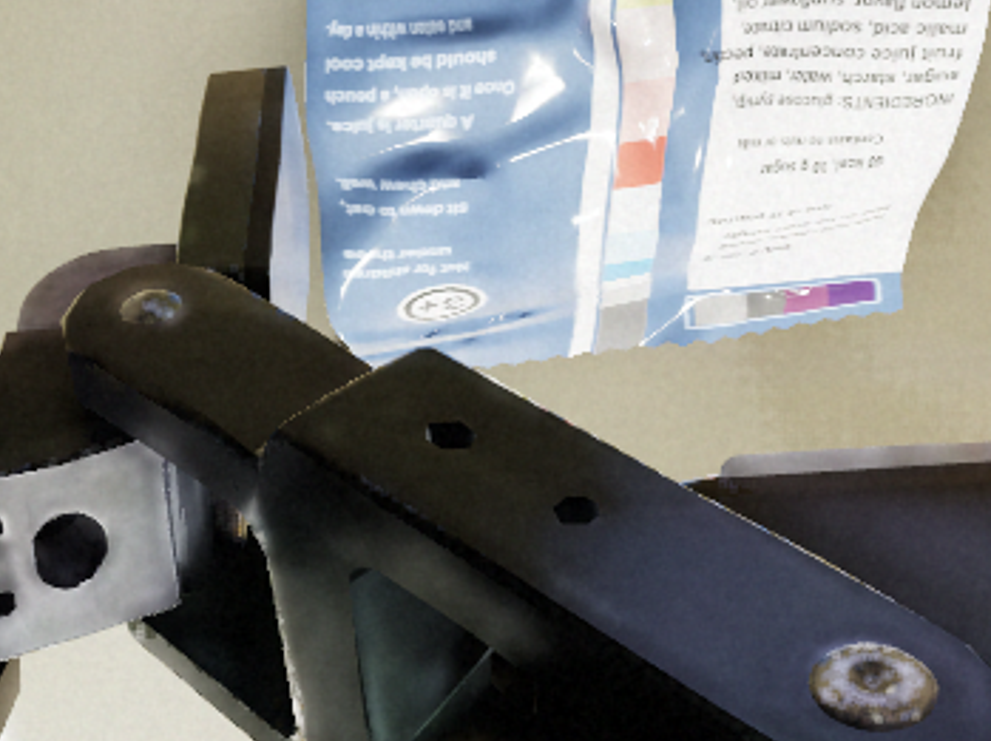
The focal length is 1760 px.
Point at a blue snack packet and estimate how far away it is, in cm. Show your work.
Location: (603, 80)
Edge pixels: (304, 84), (985, 36)
Span in pixels = √((985 − 304)² + (84 − 36)²) = 683 px
Actual span ≈ 6.6 cm
Depth = focal length × actual span ÷ span in pixels = 1760 × 6.6 ÷ 683 = 17.0 cm
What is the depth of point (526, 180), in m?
0.178
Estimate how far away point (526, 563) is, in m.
0.085
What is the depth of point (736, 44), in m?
0.171
